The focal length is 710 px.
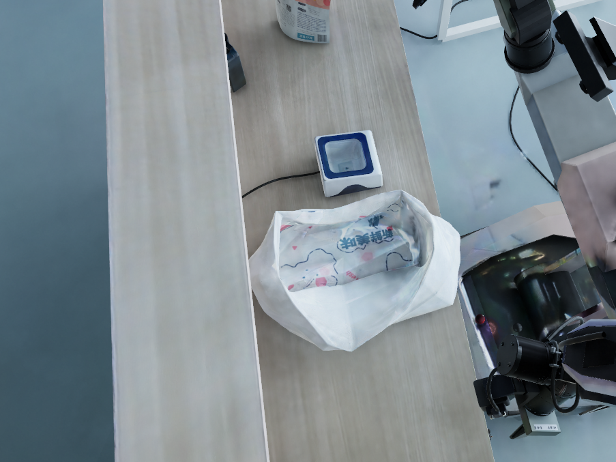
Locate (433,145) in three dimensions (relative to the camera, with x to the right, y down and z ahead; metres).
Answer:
(0.384, -0.261, 2.169)

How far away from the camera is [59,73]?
7.794ft

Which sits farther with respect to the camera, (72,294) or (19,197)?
(19,197)

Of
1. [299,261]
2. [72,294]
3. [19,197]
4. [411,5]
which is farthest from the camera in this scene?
[411,5]

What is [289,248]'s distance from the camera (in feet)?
4.203

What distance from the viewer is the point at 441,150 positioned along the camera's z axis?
7.091ft

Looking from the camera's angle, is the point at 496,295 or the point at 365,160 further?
the point at 496,295

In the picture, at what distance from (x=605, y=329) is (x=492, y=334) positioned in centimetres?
100.7

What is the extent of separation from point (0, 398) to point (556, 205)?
1604 millimetres

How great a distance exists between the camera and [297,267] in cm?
126.5

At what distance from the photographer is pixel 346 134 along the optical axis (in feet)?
4.237

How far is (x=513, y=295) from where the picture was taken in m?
1.788

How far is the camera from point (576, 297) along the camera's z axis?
1708 millimetres

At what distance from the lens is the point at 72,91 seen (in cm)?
234.3

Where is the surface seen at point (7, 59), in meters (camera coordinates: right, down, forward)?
(-1.020, -0.584, 2.414)

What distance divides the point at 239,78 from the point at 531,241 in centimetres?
87.2

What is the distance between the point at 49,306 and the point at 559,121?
1.496 meters
